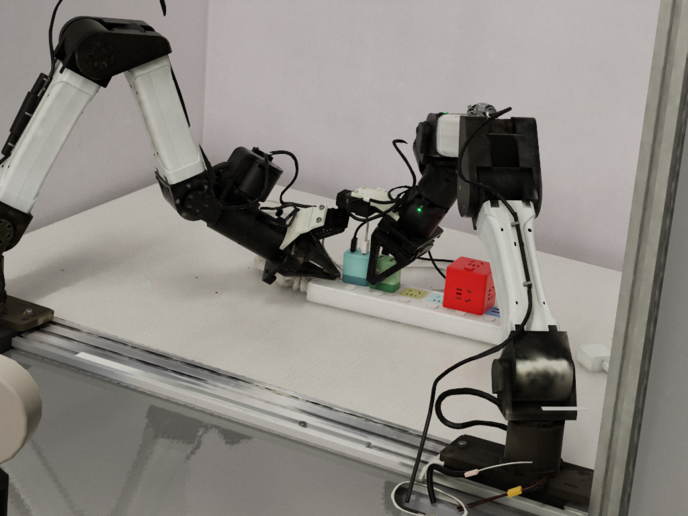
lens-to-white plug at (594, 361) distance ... 233 centimeters
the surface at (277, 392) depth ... 217 centimeters
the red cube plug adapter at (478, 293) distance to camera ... 241 centimeters
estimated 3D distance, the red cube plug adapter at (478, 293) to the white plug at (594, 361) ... 19 centimeters
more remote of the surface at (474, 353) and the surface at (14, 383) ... The surface at (474, 353)
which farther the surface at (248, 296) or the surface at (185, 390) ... The surface at (248, 296)
